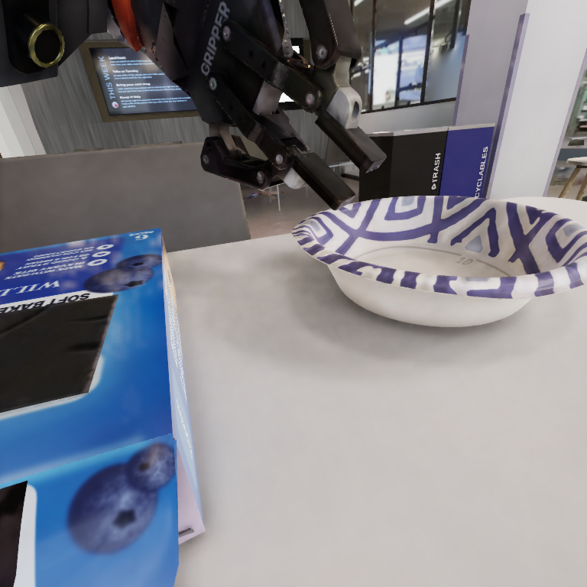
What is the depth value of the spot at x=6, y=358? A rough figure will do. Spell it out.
seven centimetres
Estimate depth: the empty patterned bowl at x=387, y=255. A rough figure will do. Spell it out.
twenty-three centimetres
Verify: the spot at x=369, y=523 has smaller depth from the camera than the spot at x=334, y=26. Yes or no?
yes
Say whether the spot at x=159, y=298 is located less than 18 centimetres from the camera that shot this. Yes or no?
yes
